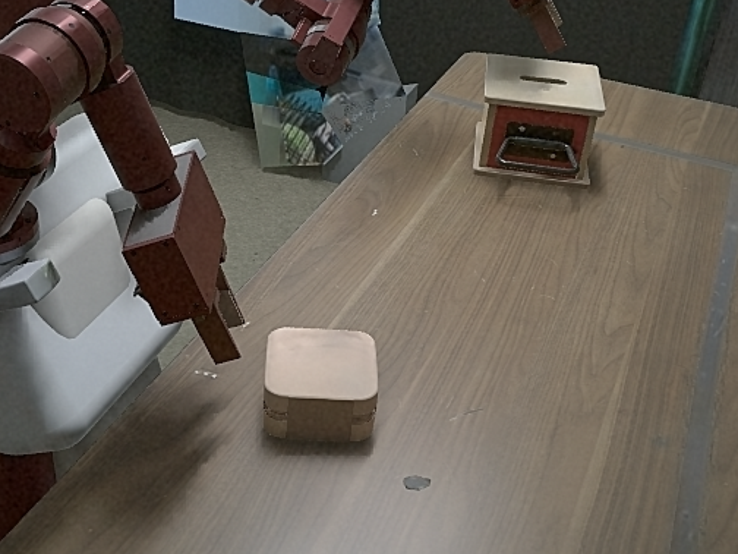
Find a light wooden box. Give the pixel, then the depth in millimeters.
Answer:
(522, 84), 1280 millimeters

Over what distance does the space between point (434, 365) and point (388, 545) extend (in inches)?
9.16

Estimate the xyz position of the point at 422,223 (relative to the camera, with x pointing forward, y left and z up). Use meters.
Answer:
(1.188, -0.063, 0.064)

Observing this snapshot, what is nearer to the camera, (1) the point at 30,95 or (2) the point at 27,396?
(1) the point at 30,95

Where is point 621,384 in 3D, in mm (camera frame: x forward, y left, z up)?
(966, -242, -104)

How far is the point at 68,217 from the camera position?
1.200m

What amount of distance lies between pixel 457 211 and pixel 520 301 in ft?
0.625

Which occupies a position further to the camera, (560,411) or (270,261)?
(270,261)

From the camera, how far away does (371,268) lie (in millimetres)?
1097

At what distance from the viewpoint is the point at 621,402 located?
944 millimetres

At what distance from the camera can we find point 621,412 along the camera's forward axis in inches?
36.70

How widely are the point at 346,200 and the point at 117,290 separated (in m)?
0.322

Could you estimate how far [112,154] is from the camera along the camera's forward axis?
0.738m

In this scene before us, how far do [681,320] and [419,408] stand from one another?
332 mm

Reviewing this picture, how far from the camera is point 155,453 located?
832 millimetres

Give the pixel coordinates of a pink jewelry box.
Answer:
[321,375]

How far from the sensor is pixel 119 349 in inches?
49.53

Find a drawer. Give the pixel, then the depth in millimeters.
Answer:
(551, 145), 1260 millimeters

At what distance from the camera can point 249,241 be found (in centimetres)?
274.5

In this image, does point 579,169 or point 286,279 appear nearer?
point 286,279
